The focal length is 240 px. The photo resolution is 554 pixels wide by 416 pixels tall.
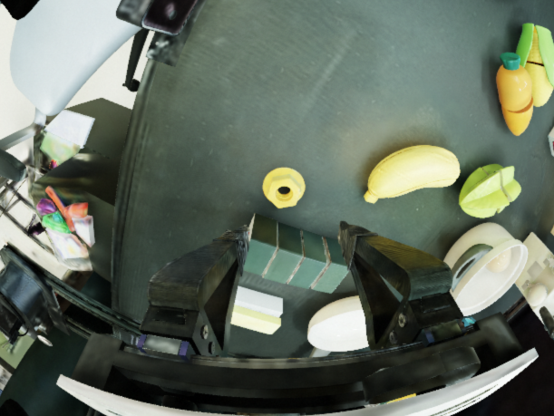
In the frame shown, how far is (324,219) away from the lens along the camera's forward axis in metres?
0.215

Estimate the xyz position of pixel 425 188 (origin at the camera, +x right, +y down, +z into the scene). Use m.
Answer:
(0.137, -0.018, 0.196)

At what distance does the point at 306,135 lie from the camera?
0.175 metres

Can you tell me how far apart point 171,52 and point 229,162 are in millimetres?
99

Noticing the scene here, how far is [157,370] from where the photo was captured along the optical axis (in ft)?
0.176

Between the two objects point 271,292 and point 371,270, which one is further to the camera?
point 271,292

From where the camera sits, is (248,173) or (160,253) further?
(160,253)

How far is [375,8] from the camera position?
12.2cm

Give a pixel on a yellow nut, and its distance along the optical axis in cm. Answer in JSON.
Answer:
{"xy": [297, 180], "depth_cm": 19.1}

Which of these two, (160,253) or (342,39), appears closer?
(342,39)

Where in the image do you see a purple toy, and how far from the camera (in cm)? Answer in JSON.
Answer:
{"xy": [44, 208], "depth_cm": 40.1}

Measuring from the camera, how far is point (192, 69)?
5.85 inches

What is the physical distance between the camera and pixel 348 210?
209mm

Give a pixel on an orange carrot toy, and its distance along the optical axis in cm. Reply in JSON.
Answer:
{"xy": [512, 89], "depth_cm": 11.4}

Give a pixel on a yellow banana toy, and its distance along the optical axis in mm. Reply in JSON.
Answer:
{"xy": [393, 172], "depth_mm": 160}

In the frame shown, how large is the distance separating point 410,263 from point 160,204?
0.204 metres

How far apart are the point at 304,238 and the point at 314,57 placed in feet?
0.474

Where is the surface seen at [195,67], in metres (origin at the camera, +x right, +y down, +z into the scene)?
(-0.058, -0.100, 0.148)

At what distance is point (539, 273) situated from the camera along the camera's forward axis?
0.187 m

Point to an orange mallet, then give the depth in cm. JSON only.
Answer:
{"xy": [82, 208], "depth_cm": 39.3}

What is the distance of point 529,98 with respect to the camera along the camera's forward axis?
0.110 m
